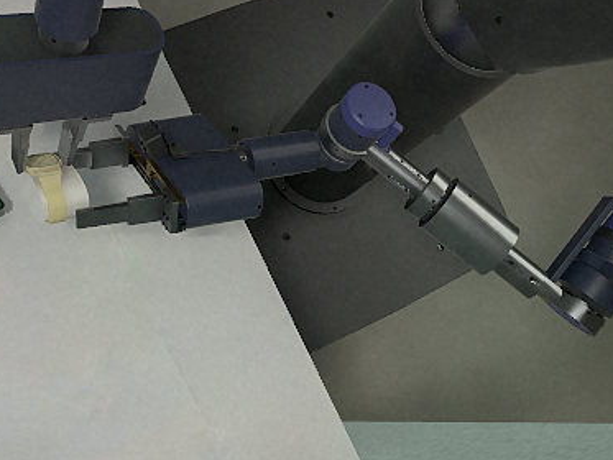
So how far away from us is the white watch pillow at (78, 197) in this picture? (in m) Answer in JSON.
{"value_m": 0.83}

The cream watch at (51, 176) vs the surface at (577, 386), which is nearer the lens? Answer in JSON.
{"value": "cream watch at (51, 176)"}

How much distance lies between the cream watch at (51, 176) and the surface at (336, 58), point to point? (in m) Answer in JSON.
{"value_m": 0.79}

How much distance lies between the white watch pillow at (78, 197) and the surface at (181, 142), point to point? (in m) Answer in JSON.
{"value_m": 0.14}

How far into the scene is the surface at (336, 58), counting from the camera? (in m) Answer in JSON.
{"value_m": 1.52}

